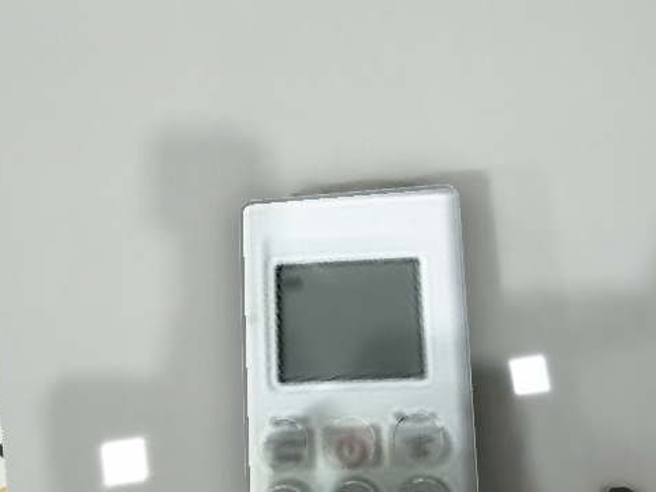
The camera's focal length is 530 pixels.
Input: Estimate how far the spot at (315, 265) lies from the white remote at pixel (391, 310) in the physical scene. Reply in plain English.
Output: Around 2.1 centimeters, point to point.
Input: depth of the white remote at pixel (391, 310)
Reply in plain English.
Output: Its depth is about 12.2 centimeters.
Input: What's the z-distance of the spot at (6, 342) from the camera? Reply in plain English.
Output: 15.6 centimeters from the camera.
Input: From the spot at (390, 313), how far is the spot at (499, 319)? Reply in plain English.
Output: Straight line: 3.8 centimeters.
